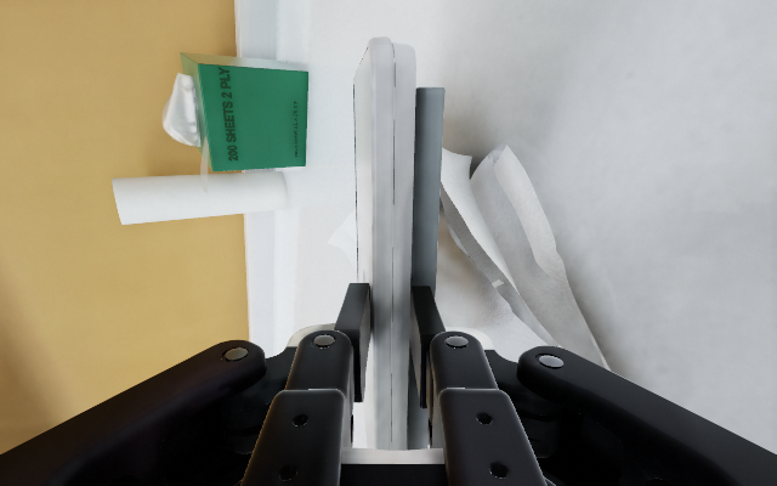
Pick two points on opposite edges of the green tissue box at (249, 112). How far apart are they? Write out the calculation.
Real size ≈ 12.2 cm
Opposite edges: (199, 121), (308, 103)
Size in the image = sqrt((308 - 199)^2 + (121 - 103)^2) = 110 px
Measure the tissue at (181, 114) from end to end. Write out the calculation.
Real size ≈ 7.5 cm
Opposite edges: (181, 74), (181, 143)
Size in the image = 143 - 74 = 69 px
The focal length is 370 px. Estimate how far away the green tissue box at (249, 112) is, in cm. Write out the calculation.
Depth = focal length * real size / size in the image = 370 * 12.2 / 110 = 41.0 cm
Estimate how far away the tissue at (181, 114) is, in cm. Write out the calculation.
Depth = focal length * real size / size in the image = 370 * 7.5 / 69 = 40.2 cm
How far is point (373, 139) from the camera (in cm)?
10.3
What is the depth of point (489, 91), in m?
0.207
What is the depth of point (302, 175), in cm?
49.6
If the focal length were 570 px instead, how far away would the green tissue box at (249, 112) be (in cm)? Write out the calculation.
Depth = focal length * real size / size in the image = 570 * 12.2 / 110 = 63.2 cm
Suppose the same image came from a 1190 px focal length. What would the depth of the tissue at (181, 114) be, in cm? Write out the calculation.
Depth = focal length * real size / size in the image = 1190 * 7.5 / 69 = 129.3 cm
